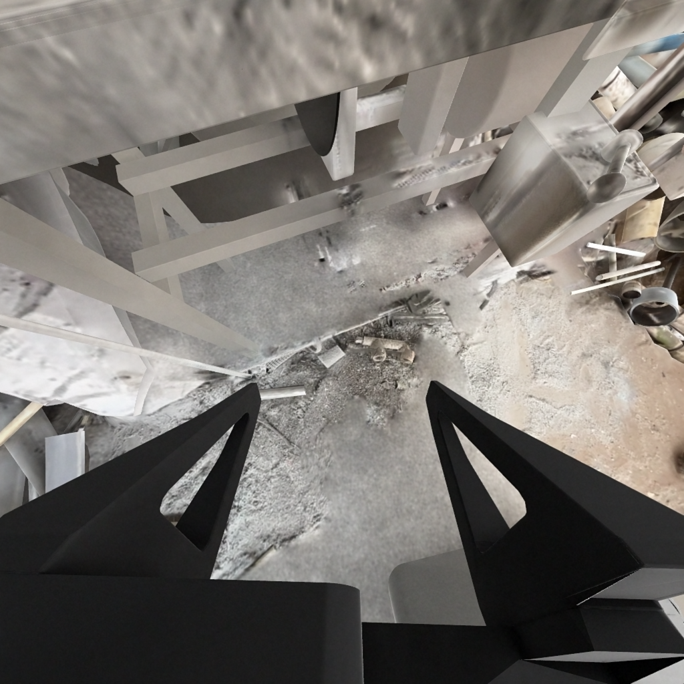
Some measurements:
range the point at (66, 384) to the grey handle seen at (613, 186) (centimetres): 87.4
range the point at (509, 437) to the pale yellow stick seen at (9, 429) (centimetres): 100.3
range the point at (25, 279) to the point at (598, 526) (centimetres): 68.3
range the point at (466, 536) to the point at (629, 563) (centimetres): 5.7
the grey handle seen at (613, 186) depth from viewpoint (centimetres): 18.7
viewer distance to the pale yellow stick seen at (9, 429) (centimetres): 53.6
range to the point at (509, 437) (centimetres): 6.4
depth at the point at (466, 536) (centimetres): 8.0
